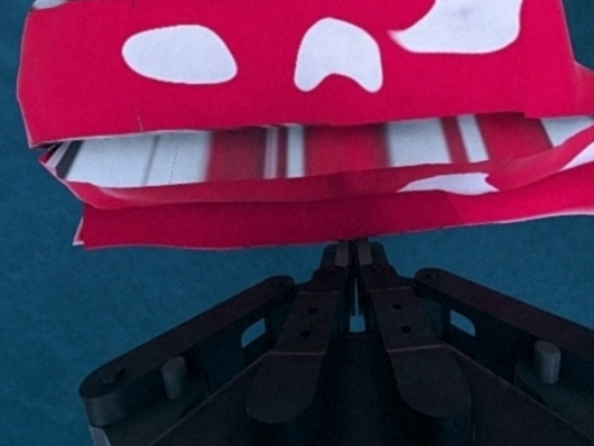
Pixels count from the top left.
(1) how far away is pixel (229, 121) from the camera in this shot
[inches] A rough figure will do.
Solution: 4 inches
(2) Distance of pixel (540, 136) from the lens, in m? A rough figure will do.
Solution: 0.10 metres
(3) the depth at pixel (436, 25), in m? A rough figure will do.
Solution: 0.09 metres
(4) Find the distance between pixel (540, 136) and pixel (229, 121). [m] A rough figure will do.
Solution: 0.11 metres
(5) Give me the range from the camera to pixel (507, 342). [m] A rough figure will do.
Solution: 0.08 metres
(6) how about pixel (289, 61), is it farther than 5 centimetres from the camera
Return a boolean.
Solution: true
